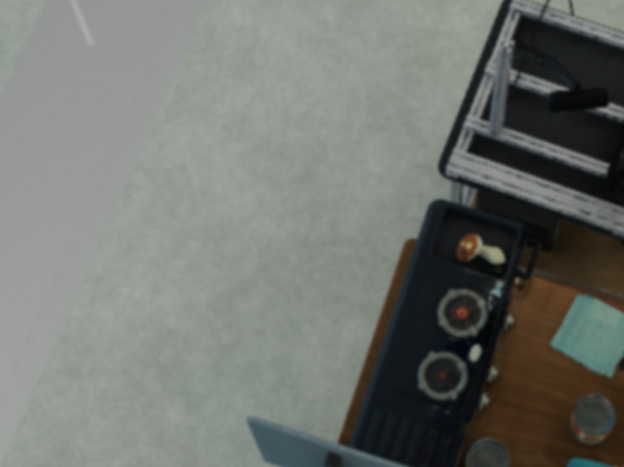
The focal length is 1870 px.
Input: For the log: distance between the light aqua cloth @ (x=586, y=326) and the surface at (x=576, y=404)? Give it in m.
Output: 0.13
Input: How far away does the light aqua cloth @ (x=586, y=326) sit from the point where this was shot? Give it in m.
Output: 3.07
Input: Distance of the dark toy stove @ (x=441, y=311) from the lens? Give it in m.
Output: 3.04
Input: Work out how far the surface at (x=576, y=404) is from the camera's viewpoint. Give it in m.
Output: 3.05
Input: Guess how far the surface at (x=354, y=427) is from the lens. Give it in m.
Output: 3.05
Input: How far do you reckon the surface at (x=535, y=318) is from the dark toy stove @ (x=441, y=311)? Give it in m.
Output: 0.17
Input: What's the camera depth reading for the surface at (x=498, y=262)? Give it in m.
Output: 3.09
